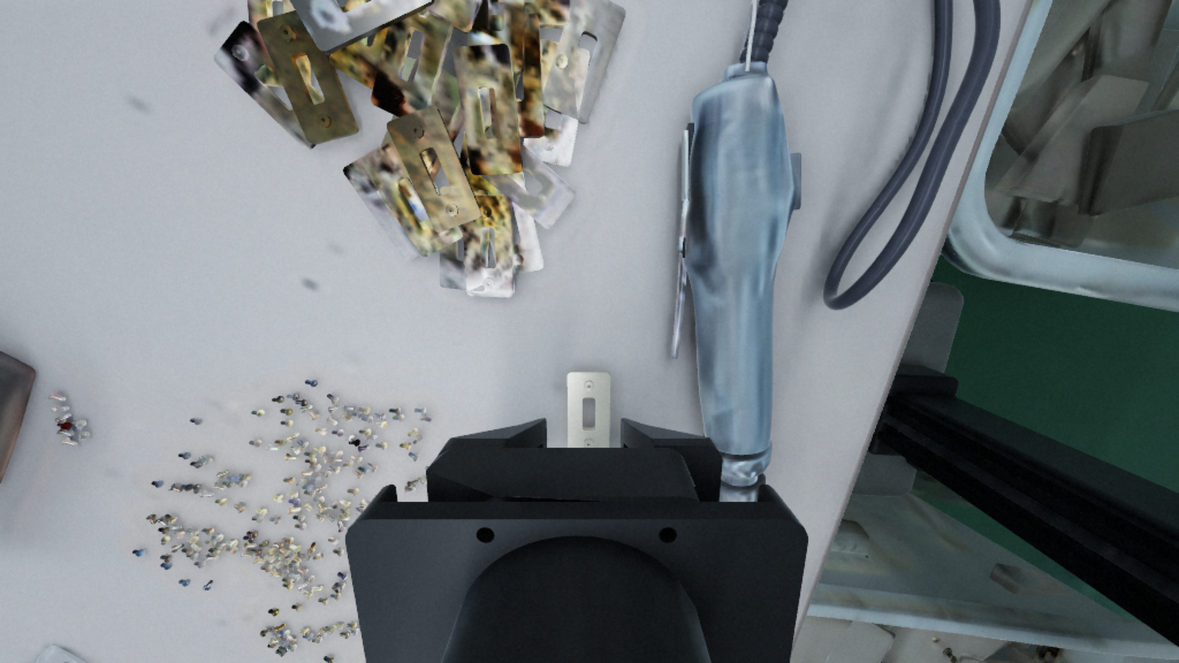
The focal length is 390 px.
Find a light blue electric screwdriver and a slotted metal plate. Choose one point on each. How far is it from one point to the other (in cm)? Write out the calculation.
Light blue electric screwdriver: at (731, 276), depth ~ 16.0 cm
Slotted metal plate: at (486, 68), depth ~ 15.5 cm
Difference across the image ~ 12.9 cm
Depth difference = 16.0 - 15.5 = 0.5 cm
Straight-line distance = sqrt(difference across the image**2 + depth difference**2) = sqrt(12.9**2 + 0.5**2) = 12.9 cm
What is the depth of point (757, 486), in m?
0.195
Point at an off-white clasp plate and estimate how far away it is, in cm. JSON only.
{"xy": [576, 391], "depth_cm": 20.5}
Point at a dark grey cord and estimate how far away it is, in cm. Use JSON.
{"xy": [941, 65], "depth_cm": 16.9}
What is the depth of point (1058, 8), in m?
0.595
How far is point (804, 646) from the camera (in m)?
0.695
